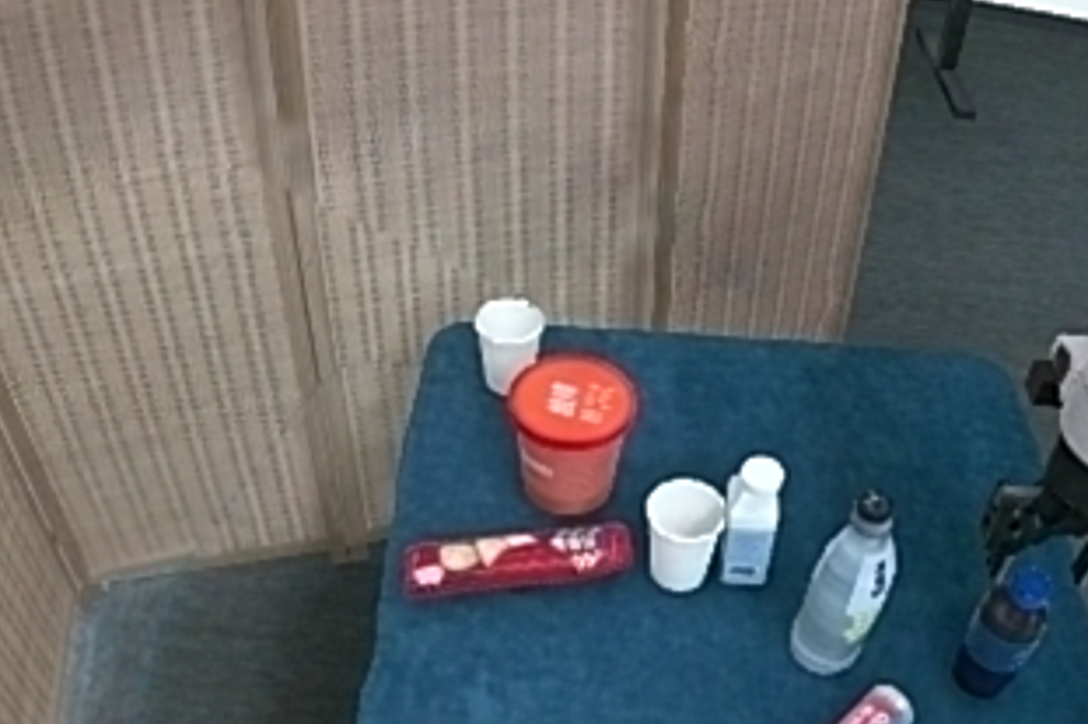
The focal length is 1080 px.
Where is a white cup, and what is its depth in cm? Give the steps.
Location: (680, 515)
Opposite edges: (687, 479), (687, 590)
Span in the image = 590 - 479 = 111 px
Physical span ~ 10.4 cm
Distance = focal length * physical span / span in the image = 1080 * 10.4 / 111 = 101.2 cm
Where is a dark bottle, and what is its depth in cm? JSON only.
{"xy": [995, 627], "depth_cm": 87.3}
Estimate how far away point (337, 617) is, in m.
1.835
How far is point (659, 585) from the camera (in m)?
1.010
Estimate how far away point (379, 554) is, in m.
1.938
